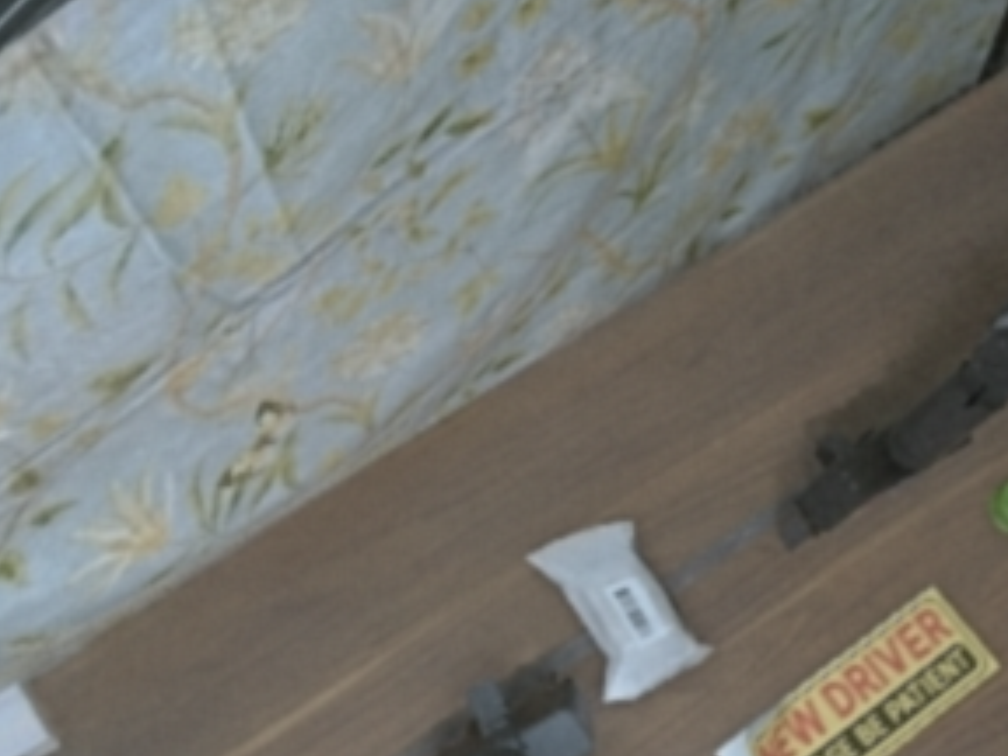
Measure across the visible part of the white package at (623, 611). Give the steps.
Real span ≈ 16.6 cm
Edge pixels: (580, 532), (662, 681)
Apparent span = √((662 - 580)² + (681 - 532)²) = 170 px
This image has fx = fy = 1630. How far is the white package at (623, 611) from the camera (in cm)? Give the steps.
Depth = focal length · real span / apparent span = 1630 · 16.6 / 170 = 159.2 cm
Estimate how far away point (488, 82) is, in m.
1.111
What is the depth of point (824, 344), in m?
1.653
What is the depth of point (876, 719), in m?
1.542
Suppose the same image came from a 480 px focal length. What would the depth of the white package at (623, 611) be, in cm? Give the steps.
Depth = focal length · real span / apparent span = 480 · 16.6 / 170 = 46.9 cm
